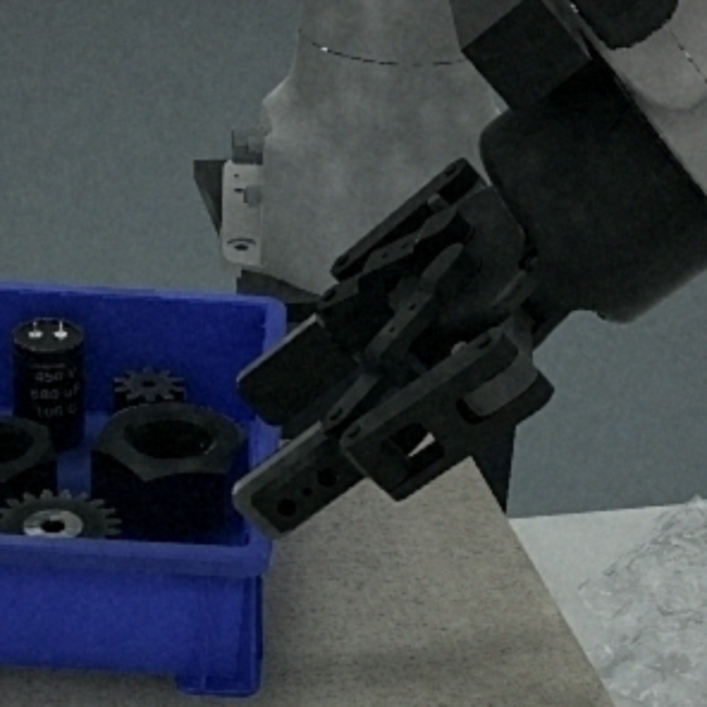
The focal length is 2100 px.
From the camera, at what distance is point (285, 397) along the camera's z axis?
2.298 feet

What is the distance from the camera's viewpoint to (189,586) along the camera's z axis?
2.330 feet

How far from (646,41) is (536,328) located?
8.9 centimetres

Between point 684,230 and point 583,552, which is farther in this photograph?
point 583,552

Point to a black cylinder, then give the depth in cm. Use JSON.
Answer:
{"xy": [37, 373], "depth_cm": 83.4}

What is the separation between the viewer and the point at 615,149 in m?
0.596

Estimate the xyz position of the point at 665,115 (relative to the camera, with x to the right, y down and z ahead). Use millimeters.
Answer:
(86, -66, 584)

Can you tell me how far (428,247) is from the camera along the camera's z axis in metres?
0.653

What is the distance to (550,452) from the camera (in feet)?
7.912

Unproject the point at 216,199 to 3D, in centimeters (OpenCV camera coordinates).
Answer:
(-8.3, -9.3, 127.4)

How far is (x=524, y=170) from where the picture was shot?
1.990 ft

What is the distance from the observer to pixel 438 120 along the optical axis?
113.1 centimetres

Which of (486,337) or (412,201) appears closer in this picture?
(486,337)

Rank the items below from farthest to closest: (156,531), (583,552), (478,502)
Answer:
1. (583,552)
2. (478,502)
3. (156,531)

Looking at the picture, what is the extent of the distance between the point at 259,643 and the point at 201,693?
28mm

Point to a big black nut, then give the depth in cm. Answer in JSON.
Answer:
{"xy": [156, 445], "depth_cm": 83.3}

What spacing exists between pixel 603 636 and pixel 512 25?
35.9 cm

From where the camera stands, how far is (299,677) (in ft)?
2.422

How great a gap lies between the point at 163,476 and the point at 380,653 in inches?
4.26
